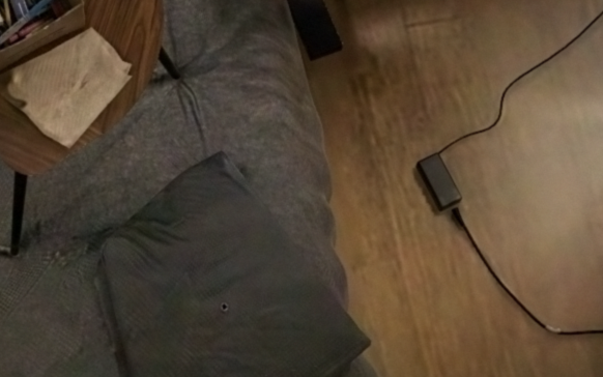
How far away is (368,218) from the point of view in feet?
17.609

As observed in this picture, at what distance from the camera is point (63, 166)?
485.8 cm

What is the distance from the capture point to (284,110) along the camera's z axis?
4.994 metres

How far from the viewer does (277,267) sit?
4800 millimetres

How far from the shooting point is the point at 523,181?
17.816 feet

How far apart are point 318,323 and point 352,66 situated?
33.76 inches

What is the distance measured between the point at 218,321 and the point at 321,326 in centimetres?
19.1

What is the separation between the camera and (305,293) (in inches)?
188.70

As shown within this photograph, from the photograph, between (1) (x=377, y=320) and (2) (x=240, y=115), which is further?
(1) (x=377, y=320)

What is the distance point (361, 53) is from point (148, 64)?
1.114 metres

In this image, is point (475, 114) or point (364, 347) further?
point (475, 114)

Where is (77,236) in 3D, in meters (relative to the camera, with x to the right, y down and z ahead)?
(-0.415, 0.089, 4.829)

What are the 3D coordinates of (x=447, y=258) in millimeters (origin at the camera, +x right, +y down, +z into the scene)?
(298, 143, 5359)

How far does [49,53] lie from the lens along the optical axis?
4428 millimetres

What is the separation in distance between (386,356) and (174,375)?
0.693m

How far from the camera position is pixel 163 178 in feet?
15.966

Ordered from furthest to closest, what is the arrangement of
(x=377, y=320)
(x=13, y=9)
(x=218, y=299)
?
(x=377, y=320), (x=218, y=299), (x=13, y=9)
